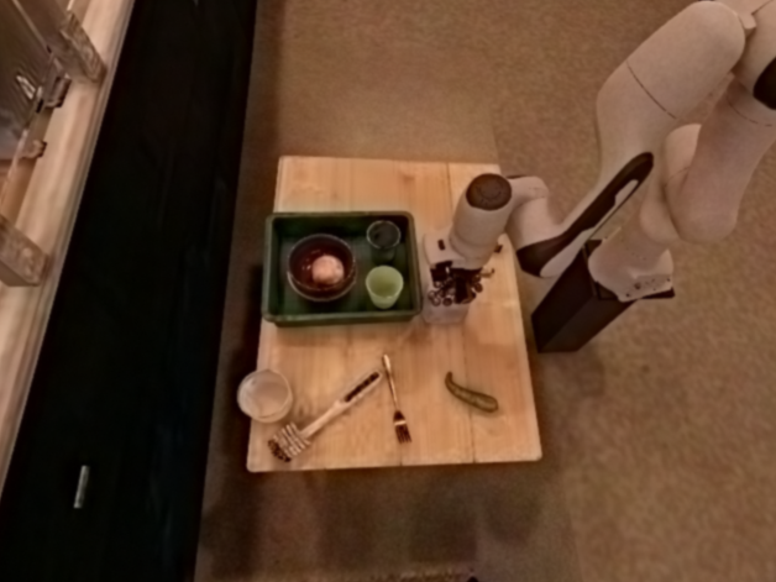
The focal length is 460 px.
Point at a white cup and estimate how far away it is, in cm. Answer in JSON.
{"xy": [263, 386], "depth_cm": 95.5}
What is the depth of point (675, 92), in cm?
58.3
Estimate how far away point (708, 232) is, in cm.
83.1
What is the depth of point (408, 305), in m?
1.079
